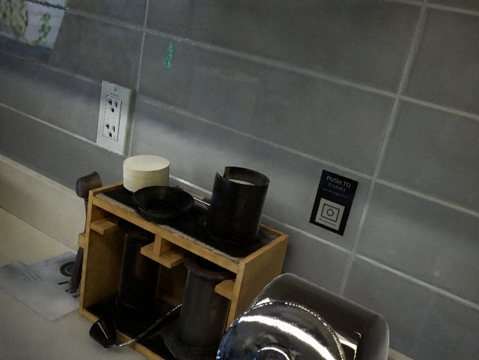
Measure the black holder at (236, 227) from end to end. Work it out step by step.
True size: about 10.7 cm
Endpoints: (227, 246), (247, 168)
Apparent size = sqrt((247 - 227)^2 + (246 - 168)^2) = 81 px
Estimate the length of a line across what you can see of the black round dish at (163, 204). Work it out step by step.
True size: about 7.7 cm
Endpoints: (134, 204), (194, 204)
Apparent size = 194 - 134 = 60 px
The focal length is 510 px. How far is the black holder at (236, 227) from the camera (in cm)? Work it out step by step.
Depth = focal length * true size / apparent size = 510 * 10.7 / 81 = 67.4 cm
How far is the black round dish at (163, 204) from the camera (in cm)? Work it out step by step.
Depth = focal length * true size / apparent size = 510 * 7.7 / 60 = 65.5 cm
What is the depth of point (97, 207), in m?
0.71
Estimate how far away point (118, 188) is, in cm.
73.2
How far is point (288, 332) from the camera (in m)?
0.50
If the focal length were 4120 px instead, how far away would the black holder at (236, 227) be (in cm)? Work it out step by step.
Depth = focal length * true size / apparent size = 4120 * 10.7 / 81 = 544.2 cm
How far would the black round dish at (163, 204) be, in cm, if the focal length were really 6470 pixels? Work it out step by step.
Depth = focal length * true size / apparent size = 6470 * 7.7 / 60 = 830.3 cm
